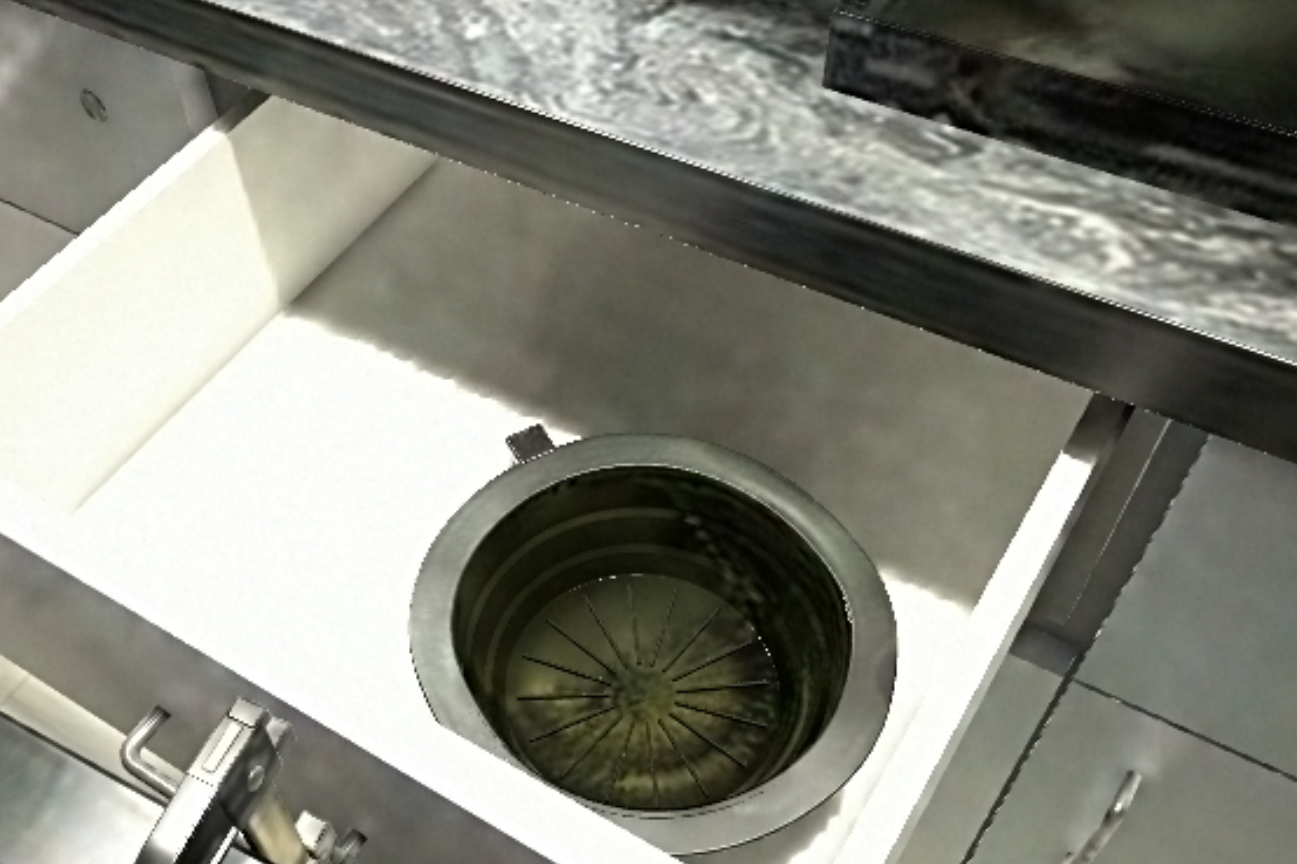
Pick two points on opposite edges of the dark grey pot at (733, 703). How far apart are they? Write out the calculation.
True size ≈ 19.1 cm
Edges: (454, 510), (872, 748)
Size in the image = √((872 - 454)² + (748 - 510)²) = 481 px
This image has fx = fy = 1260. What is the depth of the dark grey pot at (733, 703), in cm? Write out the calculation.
Depth = focal length × true size / size in the image = 1260 × 19.1 / 481 = 50.0 cm
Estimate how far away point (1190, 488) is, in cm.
45.0
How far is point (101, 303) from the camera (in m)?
0.592
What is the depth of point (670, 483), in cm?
54.0
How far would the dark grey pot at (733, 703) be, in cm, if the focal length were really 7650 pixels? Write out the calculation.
Depth = focal length × true size / size in the image = 7650 × 19.1 / 481 = 303.8 cm
